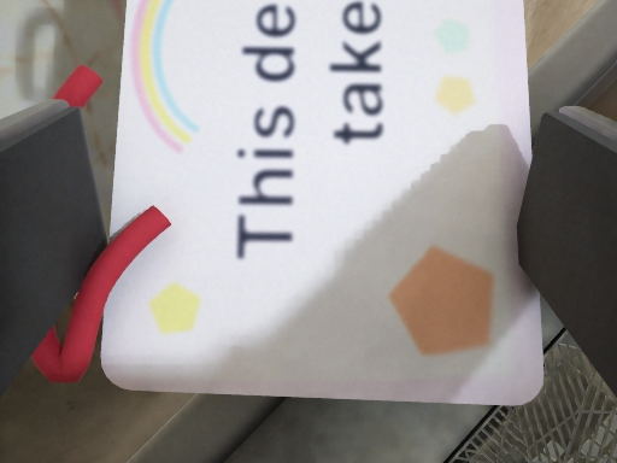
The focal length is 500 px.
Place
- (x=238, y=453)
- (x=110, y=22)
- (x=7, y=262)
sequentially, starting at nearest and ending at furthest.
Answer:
1. (x=7, y=262)
2. (x=238, y=453)
3. (x=110, y=22)

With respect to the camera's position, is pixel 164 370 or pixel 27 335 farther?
pixel 164 370

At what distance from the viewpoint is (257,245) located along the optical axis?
0.094m

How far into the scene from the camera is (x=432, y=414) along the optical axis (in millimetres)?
270

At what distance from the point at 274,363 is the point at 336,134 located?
0.148ft

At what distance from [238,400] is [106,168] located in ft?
0.565

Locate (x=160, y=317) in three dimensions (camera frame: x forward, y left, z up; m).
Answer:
(0.091, 0.027, -0.016)

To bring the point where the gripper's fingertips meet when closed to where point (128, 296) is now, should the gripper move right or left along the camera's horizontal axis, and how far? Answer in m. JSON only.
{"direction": "left", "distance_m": 0.034}

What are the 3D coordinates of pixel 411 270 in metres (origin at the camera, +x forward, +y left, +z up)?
(0.094, -0.019, -0.007)

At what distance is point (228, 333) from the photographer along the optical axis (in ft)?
0.299

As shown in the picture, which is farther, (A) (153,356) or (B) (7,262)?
(A) (153,356)

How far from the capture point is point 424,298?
0.093 meters

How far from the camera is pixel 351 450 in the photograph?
0.207 m

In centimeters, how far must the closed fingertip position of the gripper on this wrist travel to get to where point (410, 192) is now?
1.9

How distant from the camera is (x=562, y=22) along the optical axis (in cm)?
54.3

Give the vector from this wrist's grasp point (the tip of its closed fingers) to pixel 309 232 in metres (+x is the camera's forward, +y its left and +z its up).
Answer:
(0.002, 0.001, -0.009)

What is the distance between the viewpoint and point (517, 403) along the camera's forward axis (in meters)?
0.091

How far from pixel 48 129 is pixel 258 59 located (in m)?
0.043

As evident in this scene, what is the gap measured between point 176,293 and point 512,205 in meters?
0.066

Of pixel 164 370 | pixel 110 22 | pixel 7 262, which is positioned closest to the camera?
pixel 7 262

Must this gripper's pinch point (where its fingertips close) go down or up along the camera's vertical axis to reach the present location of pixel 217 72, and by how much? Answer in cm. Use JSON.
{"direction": "up", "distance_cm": 2.3}

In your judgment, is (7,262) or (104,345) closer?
(7,262)

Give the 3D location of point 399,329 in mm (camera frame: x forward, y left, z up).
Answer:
(92, -17, -18)

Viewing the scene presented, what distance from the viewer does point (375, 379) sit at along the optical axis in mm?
90

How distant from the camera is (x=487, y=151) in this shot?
0.098 meters

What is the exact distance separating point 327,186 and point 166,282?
35 mm

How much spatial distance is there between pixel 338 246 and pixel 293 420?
7.8 cm
